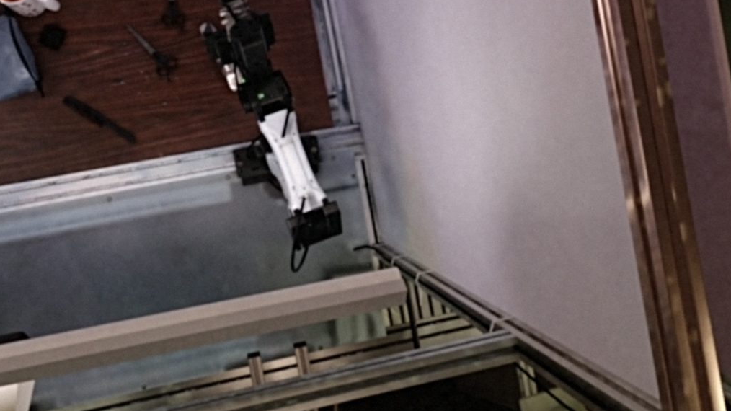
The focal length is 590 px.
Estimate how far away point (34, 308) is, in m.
1.350
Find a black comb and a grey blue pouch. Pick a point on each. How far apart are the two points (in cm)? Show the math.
Black comb: at (131, 136), depth: about 137.6 cm
Grey blue pouch: at (16, 65), depth: about 126.8 cm
Difference across the image: about 26.1 cm
Depth difference = 137.6 - 126.8 = 10.8 cm
Distance = sqrt(difference across the image^2 + depth difference^2) = sqrt(26.1^2 + 10.8^2) = 28.2 cm
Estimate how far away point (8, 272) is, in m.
1.344
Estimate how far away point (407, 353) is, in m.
0.697
